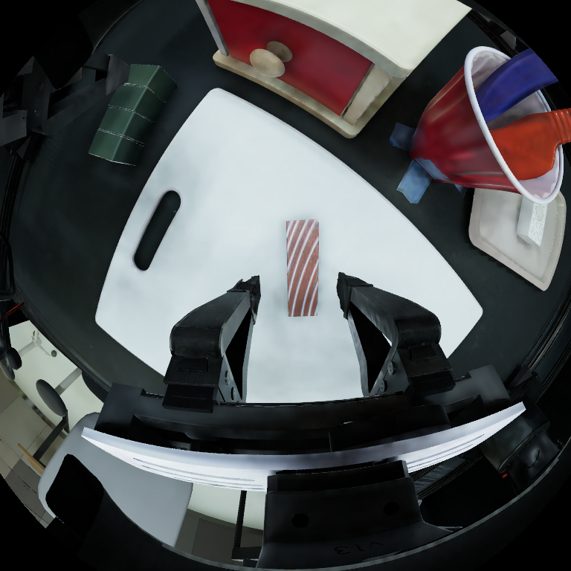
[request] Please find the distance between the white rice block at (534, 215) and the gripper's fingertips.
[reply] 28.2 cm
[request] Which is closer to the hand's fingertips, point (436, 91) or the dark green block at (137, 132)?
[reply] the dark green block at (137, 132)
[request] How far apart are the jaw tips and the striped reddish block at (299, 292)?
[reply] 3.4 cm
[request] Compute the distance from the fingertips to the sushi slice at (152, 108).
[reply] 19.2 cm
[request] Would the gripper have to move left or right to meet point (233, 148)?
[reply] left
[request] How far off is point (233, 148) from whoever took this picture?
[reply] 16.1 cm
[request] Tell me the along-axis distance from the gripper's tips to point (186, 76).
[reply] 10.9 cm
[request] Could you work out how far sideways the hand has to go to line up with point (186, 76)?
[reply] left 9.7 cm
